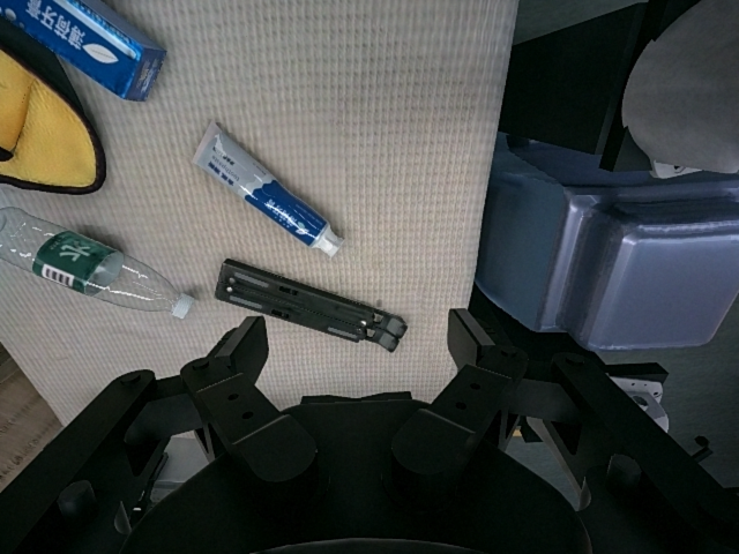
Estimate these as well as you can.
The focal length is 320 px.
<question>camera to the clear plastic bottle at 32,255 distance pls
(Unit: inches) Round it.</question>
<answer>14</answer>
<question>camera to the spot at 82,457 distance pls
(Unit: inches) Round it.</question>
<answer>3</answer>
<question>camera to the black folding stand at 237,292 distance pls
(Unit: inches) Round it.</question>
<answer>17</answer>
<question>camera to the spot at 217,27 distance pls
(Unit: inches) Round it.</question>
<answer>12</answer>
<question>camera to the spot at 139,543 distance pls
(Unit: inches) Round it.</question>
<answer>2</answer>
<question>camera to the spot at 555,268 distance pls
(Unit: inches) Round it.</question>
<answer>20</answer>
<question>How far apart are the black folding stand at 237,292 and the clear plastic bottle at 32,255 in real space, point to point? (Unit: inches) Round it.</question>
<answer>9</answer>
